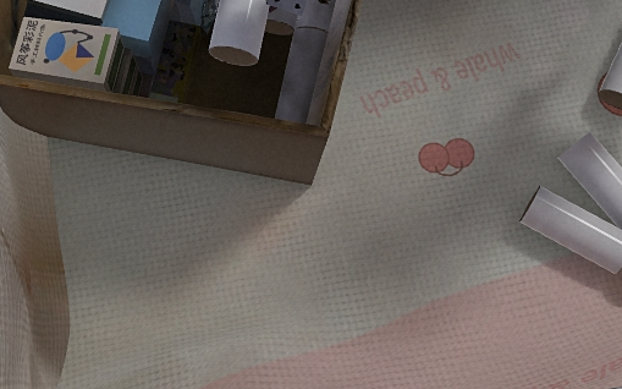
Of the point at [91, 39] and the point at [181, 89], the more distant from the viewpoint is the point at [181, 89].
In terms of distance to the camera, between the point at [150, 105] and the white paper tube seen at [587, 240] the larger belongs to the white paper tube seen at [587, 240].
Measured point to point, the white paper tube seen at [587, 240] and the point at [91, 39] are 498 mm apart.
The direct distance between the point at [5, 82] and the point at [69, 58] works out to 58 mm.
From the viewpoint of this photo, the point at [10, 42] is 879 mm away.
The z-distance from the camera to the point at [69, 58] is 835 mm.
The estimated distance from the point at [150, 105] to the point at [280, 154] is 142 mm.
